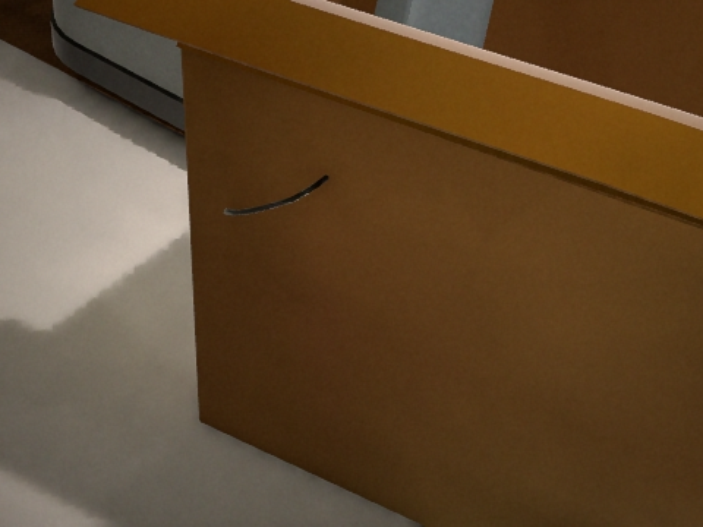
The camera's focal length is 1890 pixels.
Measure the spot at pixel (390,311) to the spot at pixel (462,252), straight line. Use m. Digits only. 0.12
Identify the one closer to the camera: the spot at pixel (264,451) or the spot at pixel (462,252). spot at pixel (462,252)
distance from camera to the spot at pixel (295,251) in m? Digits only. 1.83
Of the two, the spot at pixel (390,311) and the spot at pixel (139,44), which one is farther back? spot at pixel (139,44)
